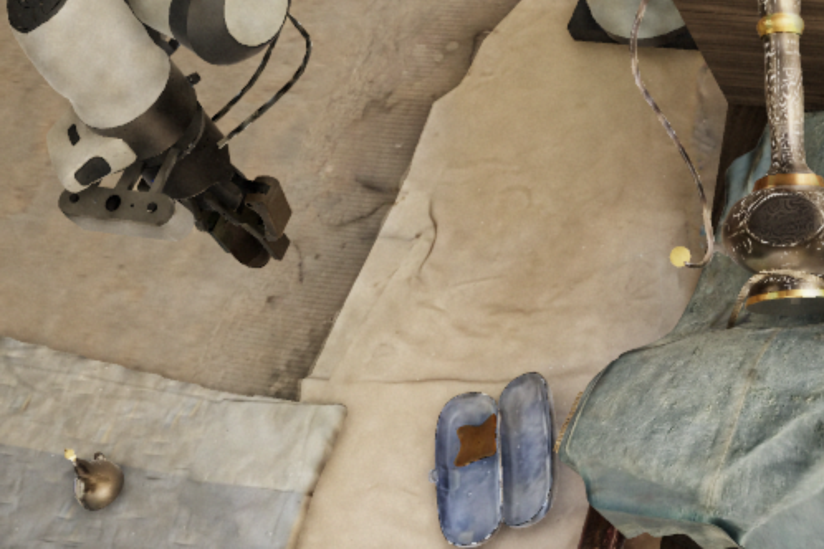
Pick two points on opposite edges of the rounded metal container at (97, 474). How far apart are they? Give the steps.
Real size ≈ 4.8 cm
Edge pixels: (72, 481), (122, 469)
Size in pixels = √((122 - 72)² + (481 - 469)²) = 51 px
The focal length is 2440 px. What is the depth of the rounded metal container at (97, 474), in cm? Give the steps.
Distance from the camera = focal length × real size / size in pixels = 2440 × 4.8 / 51 = 229.6 cm
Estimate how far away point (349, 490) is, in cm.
226.6
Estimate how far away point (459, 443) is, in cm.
224.4
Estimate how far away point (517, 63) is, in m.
2.478
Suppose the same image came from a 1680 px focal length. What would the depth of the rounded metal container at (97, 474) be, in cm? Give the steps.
Distance from the camera = focal length × real size / size in pixels = 1680 × 4.8 / 51 = 158.1 cm
